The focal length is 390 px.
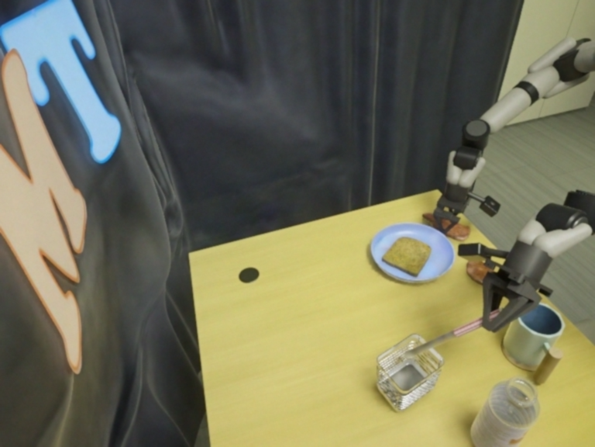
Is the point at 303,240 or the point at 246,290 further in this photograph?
the point at 303,240

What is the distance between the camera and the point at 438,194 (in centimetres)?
123.4

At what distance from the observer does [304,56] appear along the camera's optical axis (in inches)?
54.51

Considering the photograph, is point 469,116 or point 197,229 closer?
point 197,229

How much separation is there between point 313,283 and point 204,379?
344 mm

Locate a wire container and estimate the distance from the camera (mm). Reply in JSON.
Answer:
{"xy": [403, 387], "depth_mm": 773}

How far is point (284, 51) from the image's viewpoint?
52.92 inches

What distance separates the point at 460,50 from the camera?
1.633 m

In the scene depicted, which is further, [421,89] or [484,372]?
[421,89]

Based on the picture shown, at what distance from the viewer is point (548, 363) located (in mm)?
707

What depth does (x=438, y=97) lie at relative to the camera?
1.719 m

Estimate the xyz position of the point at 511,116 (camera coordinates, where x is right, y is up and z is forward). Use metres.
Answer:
(0.523, 0.262, 0.953)

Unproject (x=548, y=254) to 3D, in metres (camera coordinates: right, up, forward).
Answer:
(0.371, -0.045, 0.575)

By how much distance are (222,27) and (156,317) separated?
922 millimetres

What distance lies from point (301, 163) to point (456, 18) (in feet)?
2.719

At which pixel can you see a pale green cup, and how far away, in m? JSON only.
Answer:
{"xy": [531, 345], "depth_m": 0.746}

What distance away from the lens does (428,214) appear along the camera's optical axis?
114.3 centimetres

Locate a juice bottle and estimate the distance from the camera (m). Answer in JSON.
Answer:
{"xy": [501, 424], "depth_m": 0.594}

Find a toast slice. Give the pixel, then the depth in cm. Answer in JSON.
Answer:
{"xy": [411, 253], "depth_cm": 102.3}

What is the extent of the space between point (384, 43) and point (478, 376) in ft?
4.001

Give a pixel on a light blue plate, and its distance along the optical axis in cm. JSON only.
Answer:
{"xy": [440, 258], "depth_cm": 101.8}

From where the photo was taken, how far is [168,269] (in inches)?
40.92

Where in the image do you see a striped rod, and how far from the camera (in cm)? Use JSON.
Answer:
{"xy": [473, 324], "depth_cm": 63.4}
